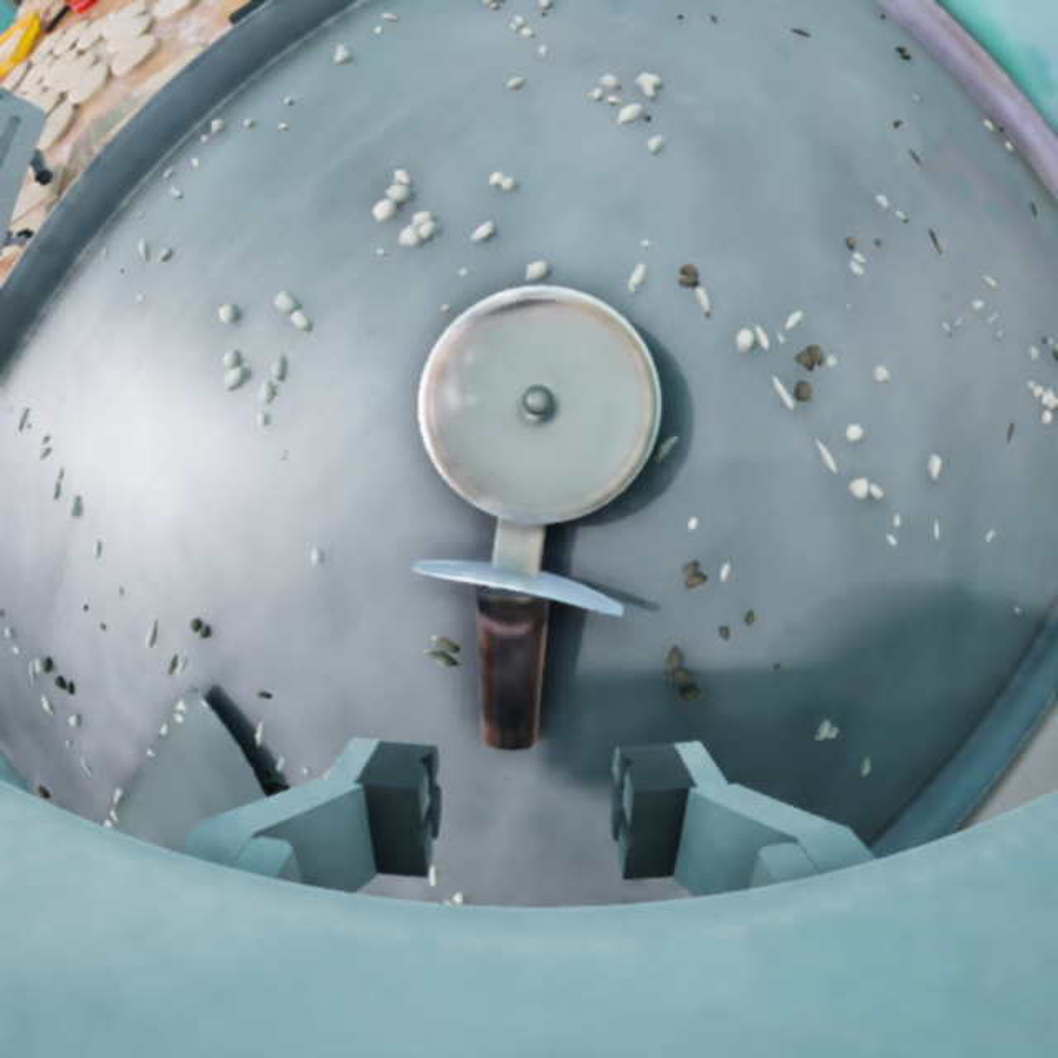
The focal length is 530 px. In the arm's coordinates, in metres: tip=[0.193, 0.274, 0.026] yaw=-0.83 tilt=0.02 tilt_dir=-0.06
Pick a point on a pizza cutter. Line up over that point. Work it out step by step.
Pizza cutter: at (536, 445)
Going straight down, the gripper lands at: (523, 685)
Gap right in the picture ≈ 0.003 m
Gap up in the picture ≈ 0.062 m
Picture right, in the arm's axes = (cos(yaw), sin(yaw)) = (cos(-0.83), sin(-0.83)) = (0.675, -0.738)
Picture up, in the arm's axes = (-sin(yaw), cos(yaw)) = (0.738, 0.675)
Move = gap right × picture right + gap up × picture up = 0.003 × (0.675, -0.738) + 0.062 × (0.738, 0.675) = (0.048, 0.040) m
Target = tip + move = (0.193, 0.274) + (0.048, 0.040) = (0.241, 0.314) m
Distance to move = √(0.048² + 0.040²) = 0.062 m
Lined up already (within 0.02 m)? 0.062 ≥ 0.02, so no
